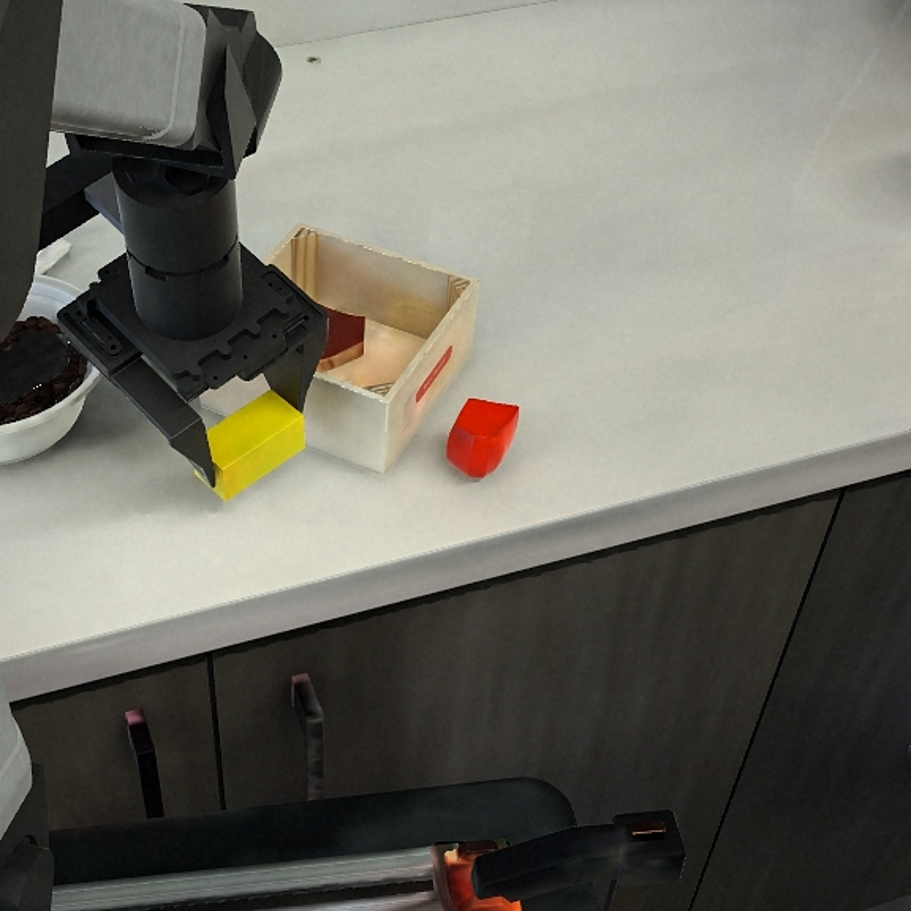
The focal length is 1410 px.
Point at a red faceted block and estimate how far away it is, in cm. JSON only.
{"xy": [476, 448], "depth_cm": 82.9}
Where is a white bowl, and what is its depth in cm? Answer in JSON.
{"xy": [35, 437], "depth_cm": 84.5}
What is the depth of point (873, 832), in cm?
133.6
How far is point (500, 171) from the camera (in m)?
1.097
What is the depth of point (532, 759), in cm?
104.1
